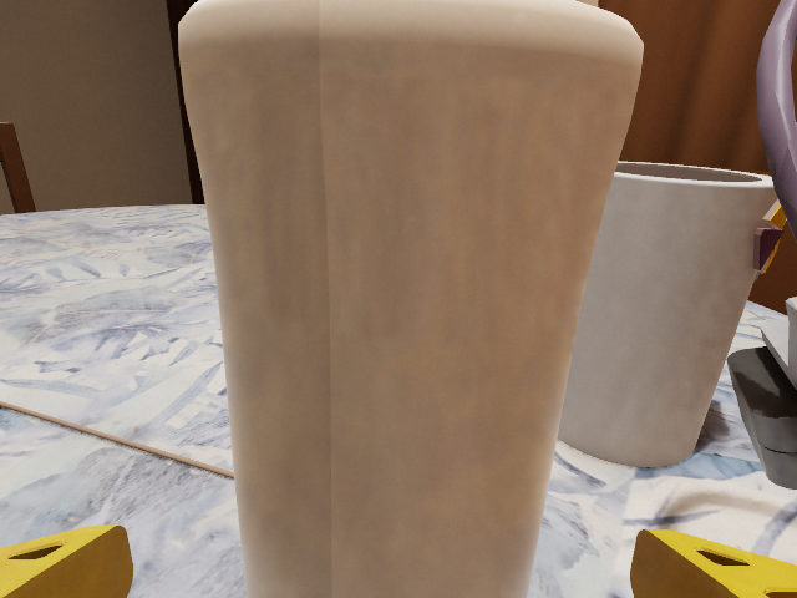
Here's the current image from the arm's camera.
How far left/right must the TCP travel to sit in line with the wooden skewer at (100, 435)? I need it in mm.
left: 157 mm
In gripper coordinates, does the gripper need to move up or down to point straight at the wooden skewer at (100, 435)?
down
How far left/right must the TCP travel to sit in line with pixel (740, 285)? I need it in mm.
right: 160 mm
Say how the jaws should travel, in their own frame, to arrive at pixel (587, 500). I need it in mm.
right: 96 mm / down: 88 mm / forward: 115 mm
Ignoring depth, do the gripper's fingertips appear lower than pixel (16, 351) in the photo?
yes
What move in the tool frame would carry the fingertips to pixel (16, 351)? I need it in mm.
left: 271 mm / down: 62 mm / forward: 235 mm
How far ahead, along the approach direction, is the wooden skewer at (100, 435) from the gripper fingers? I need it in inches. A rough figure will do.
6 in
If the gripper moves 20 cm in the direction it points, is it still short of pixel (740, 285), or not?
no
